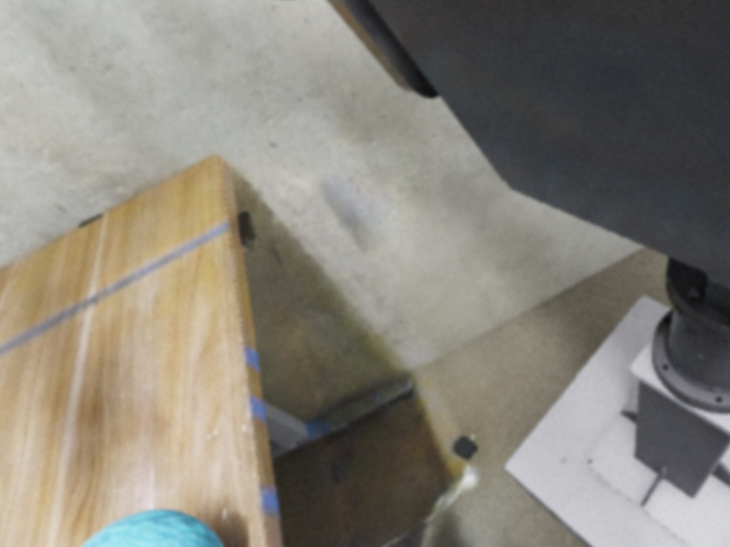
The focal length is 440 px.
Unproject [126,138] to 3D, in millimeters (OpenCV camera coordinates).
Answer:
(-335, -199, 839)

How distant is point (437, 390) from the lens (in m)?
1.34

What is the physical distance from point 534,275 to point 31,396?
3.597 feet

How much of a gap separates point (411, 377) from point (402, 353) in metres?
0.12

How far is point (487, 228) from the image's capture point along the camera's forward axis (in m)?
1.10

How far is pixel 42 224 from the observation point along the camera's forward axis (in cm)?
91.0

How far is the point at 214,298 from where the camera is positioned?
24.44 inches

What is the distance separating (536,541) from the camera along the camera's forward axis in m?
0.95

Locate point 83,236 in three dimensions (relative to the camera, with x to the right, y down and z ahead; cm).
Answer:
(-42.3, -4.7, 88.7)

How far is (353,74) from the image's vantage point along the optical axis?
0.82 m

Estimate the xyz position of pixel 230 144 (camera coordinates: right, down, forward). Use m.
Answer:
(-0.195, -0.209, 0.868)

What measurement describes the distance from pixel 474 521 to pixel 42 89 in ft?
3.85

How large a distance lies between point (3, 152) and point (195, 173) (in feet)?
0.79

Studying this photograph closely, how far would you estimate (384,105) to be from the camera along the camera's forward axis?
0.86 metres

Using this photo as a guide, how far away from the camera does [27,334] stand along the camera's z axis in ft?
2.51

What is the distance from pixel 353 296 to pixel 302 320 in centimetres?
14.0

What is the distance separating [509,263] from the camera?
1.20 m
